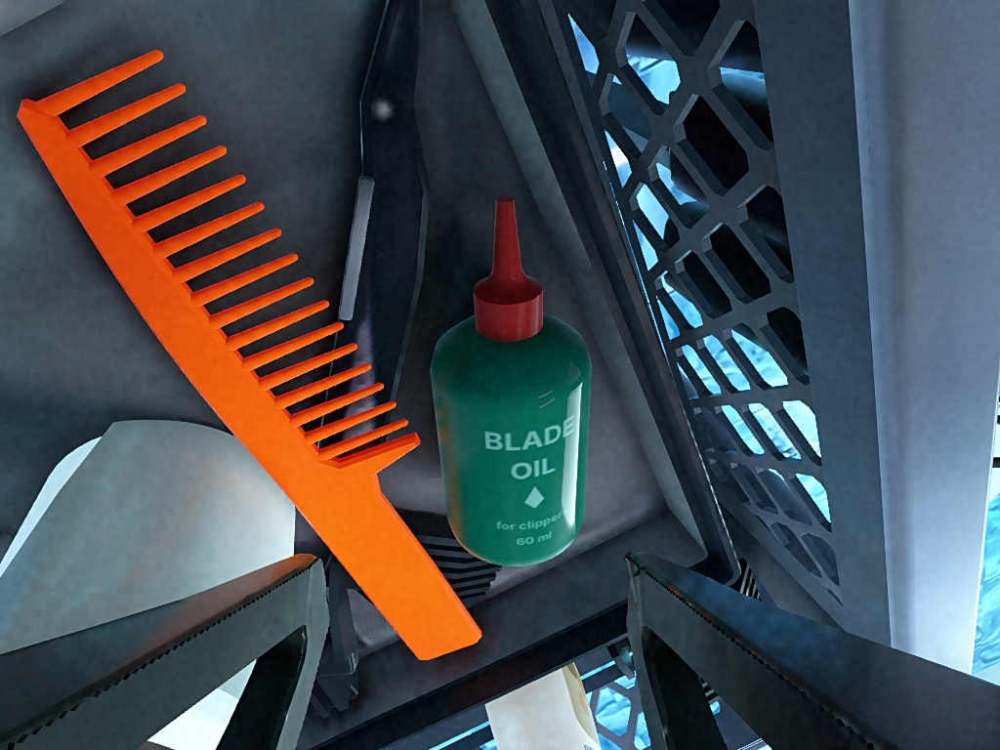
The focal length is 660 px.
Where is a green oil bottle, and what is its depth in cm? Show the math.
Position in the image: (523, 479)
Endpoints: (438, 443), (588, 437)
Apparent size = sqrt((588 - 438)^2 + (443 - 437)^2) = 150 px
Real size ≈ 4.0 cm
Distance from the camera = focal length * real size / apparent size = 660 * 4.0 / 150 = 17.6 cm
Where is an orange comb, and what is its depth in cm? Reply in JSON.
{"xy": [384, 567], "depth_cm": 20.7}
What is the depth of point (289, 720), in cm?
9.6
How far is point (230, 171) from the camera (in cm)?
15.1
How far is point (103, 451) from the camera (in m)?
0.17
